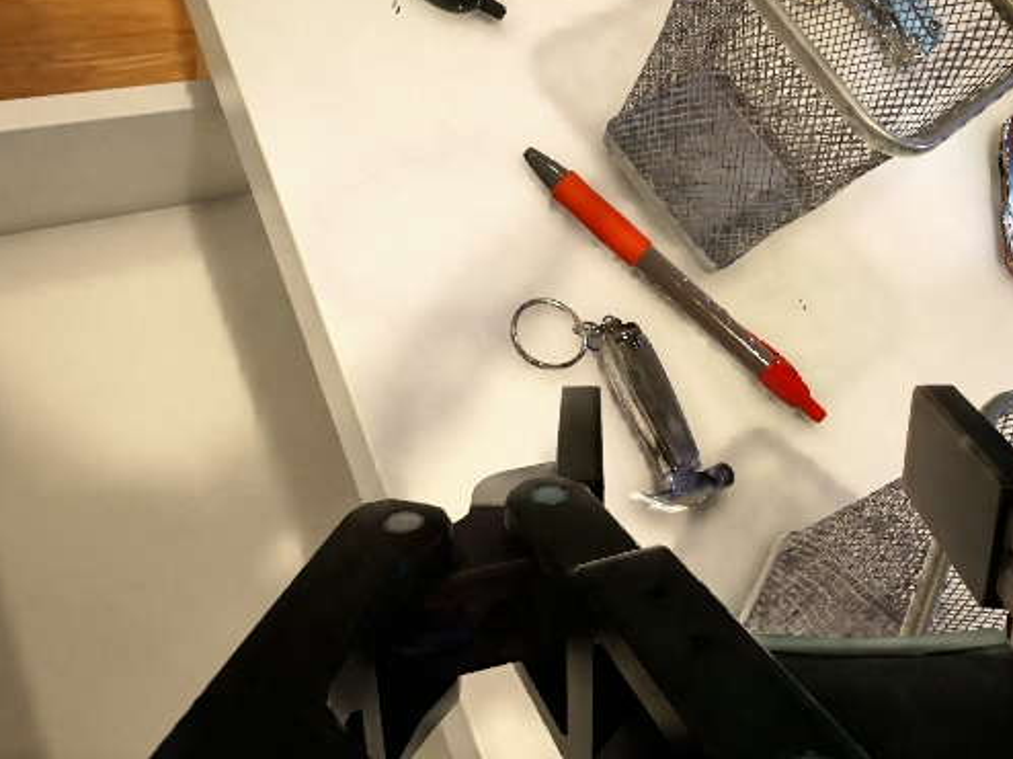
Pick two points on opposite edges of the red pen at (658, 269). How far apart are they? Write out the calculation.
Real span ≈ 14.3 cm
Edges: (525, 149), (825, 418)
Apparent span = √((825 − 525)² + (418 − 149)²) = 403 px
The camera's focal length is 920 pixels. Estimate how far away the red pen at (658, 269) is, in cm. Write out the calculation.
Depth = focal length × real span ÷ apparent span = 920 × 14.3 ÷ 403 = 32.6 cm
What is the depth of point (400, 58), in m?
0.33
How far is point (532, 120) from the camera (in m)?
0.34
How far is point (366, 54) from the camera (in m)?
0.32
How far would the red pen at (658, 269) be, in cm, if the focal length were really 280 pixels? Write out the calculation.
Depth = focal length × real span ÷ apparent span = 280 × 14.3 ÷ 403 = 9.9 cm
